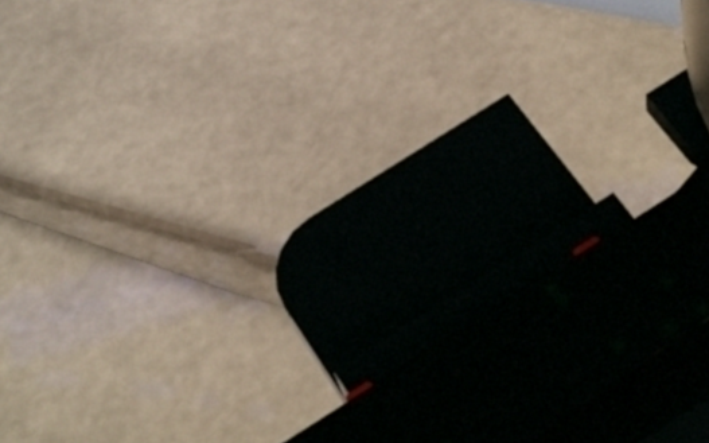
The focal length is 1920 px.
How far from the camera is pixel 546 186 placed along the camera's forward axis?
17.7cm

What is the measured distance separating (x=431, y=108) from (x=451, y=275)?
23.8cm

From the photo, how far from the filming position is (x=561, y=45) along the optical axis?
414 mm

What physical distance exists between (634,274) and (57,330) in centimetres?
26.0

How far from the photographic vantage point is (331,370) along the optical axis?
172 mm

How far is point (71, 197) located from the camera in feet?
1.370

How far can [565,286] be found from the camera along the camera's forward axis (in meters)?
0.151

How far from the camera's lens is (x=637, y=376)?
15.6 cm

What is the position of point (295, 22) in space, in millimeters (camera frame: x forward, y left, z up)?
(434, 13, 45)

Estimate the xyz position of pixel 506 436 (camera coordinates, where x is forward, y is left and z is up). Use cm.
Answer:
(14.6, -1.1, -1.6)

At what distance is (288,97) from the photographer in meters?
0.421

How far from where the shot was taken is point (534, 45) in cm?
41.5

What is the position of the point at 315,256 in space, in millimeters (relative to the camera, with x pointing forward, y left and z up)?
(177, 4, -3)

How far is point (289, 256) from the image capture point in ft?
0.583
